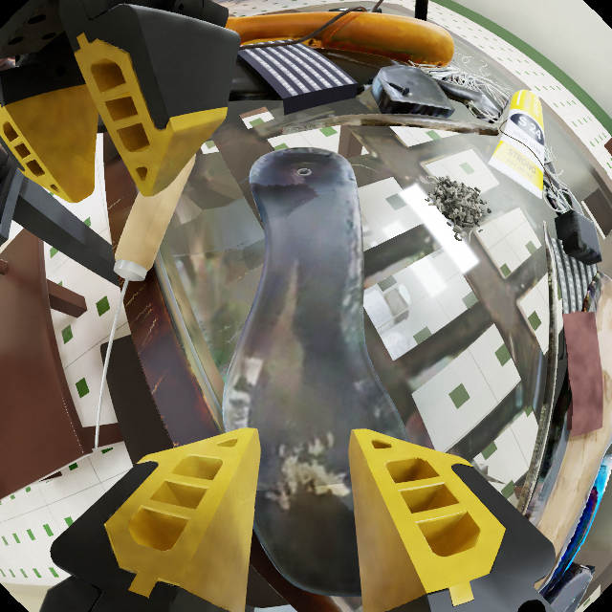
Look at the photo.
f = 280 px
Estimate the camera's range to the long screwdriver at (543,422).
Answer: 10.4 cm
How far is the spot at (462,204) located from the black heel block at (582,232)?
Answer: 9.2 cm
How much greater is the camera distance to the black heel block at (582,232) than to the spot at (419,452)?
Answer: 5.1 cm
